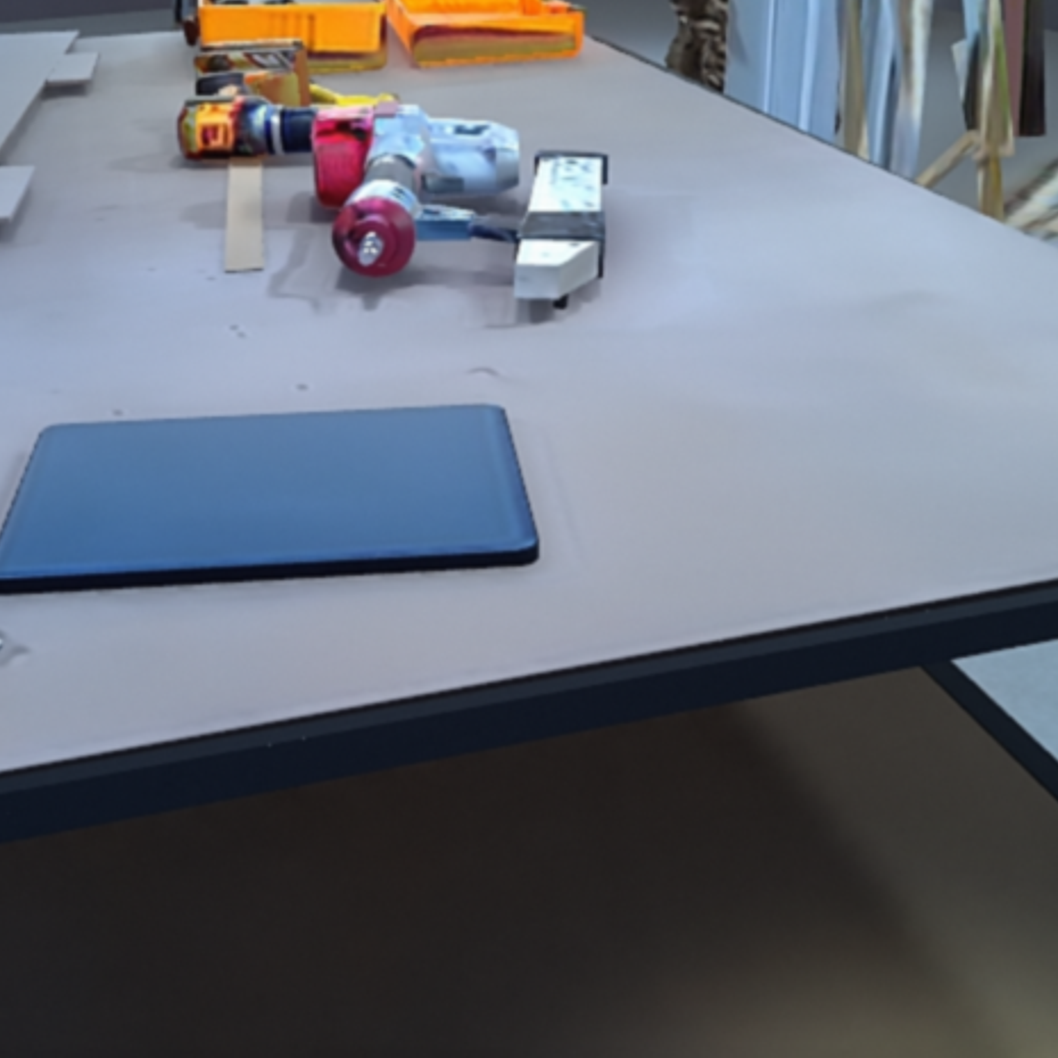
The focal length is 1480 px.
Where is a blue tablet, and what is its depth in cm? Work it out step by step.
Pixel: (444, 492)
Edge pixels: (9, 511), (522, 482)
Size in pixels = sqrt((522 - 9)**2 + (511 - 482)**2) = 514 px
Actual size ~ 25.7 cm
Depth = focal length * actual size / size in pixels = 1480 * 25.7 / 514 = 74.0 cm
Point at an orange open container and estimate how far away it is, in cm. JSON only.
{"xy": [431, 35], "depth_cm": 181.0}
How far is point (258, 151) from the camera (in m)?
1.395
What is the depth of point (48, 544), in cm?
70.5
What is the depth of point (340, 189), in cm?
120.9
